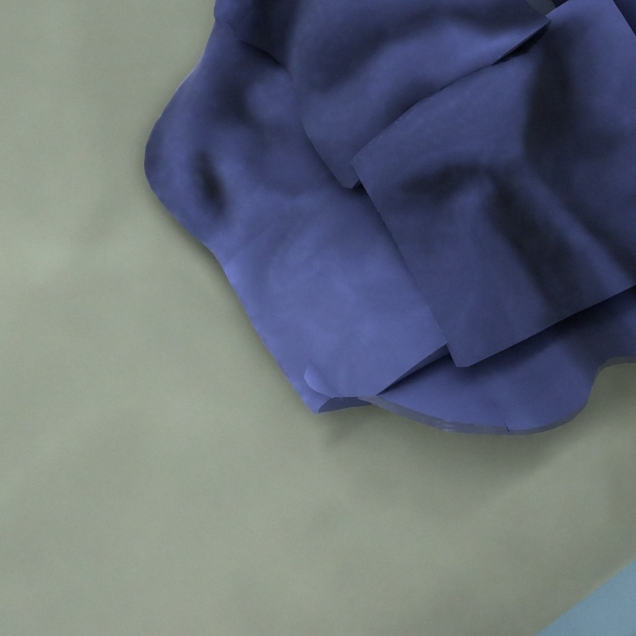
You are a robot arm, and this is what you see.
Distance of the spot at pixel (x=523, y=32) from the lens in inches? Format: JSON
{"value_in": 5.7}
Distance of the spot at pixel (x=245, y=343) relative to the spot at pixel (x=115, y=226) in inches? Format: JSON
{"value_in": 2.6}
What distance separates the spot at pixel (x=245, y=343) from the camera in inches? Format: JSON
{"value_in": 9.6}
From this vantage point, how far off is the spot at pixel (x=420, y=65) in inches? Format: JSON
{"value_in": 6.0}
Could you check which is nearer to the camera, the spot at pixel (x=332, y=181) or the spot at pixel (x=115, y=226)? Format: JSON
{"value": "spot at pixel (x=332, y=181)"}
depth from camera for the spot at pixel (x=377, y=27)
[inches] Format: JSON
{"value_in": 6.3}
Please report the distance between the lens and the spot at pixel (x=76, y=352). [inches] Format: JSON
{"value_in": 9.5}
